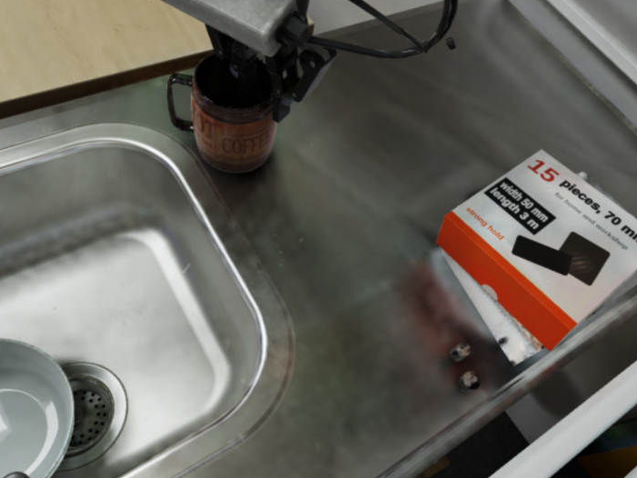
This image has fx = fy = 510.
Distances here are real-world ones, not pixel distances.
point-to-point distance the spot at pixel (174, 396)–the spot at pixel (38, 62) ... 0.435 meters.
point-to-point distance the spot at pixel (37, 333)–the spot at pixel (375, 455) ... 0.426 meters.
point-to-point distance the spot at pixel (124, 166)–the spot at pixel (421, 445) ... 0.461 meters.
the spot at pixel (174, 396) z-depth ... 0.613 meters.
